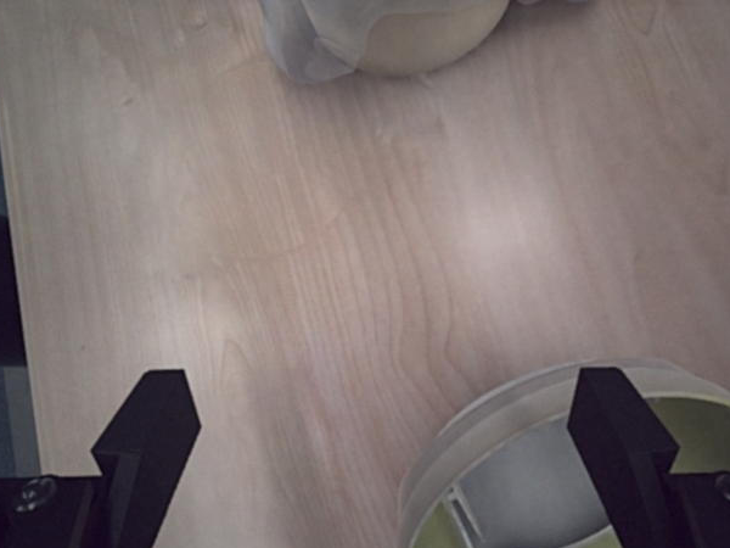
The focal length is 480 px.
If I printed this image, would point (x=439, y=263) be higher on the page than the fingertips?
Yes.
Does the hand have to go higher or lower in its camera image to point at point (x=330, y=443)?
Down.
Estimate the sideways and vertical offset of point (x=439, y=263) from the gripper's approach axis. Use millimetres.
35 millimetres to the right, then 58 millimetres down.
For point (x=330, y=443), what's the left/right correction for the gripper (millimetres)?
25 millimetres to the left.
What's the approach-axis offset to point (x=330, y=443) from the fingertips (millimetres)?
114 millimetres.
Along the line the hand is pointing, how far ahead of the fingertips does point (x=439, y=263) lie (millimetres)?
168 millimetres.
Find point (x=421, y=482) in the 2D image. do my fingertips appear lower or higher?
Higher.
